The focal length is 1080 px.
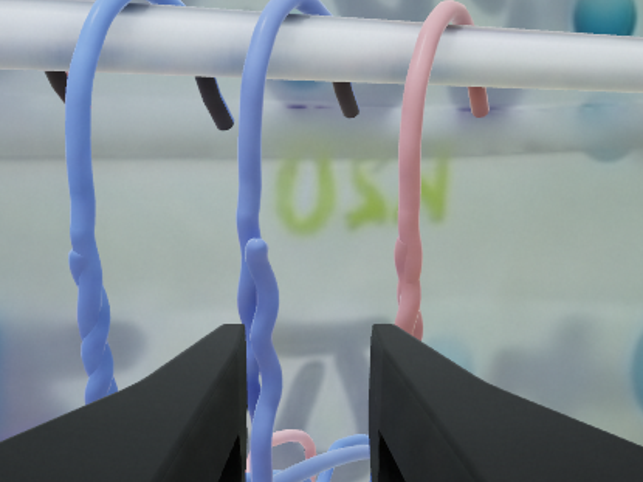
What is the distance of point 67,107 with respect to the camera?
172 mm

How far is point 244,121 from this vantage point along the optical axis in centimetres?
18.7

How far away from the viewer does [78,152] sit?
0.567ft

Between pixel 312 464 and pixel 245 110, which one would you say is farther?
pixel 312 464

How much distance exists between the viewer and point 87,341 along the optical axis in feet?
0.611

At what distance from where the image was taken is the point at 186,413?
8.3 centimetres

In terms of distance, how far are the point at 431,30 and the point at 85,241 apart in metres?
0.077

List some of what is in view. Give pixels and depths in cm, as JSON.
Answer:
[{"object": "blue hanger", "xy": [251, 306], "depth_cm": 20.1}, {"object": "pink hanger", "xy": [440, 19], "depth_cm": 20.8}]

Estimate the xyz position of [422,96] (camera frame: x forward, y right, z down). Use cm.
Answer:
(20.1, 1.9, -2.7)

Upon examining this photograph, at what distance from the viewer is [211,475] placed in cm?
9.2

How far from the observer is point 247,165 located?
0.621ft

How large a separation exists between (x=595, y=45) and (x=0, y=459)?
188 millimetres

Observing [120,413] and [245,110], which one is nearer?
[120,413]

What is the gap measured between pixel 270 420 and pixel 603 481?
145mm

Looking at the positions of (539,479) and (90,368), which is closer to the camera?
(539,479)

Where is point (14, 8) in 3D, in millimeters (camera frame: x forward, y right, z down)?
(175, -50, -38)

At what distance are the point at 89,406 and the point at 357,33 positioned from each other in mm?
133

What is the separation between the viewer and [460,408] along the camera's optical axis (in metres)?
0.085
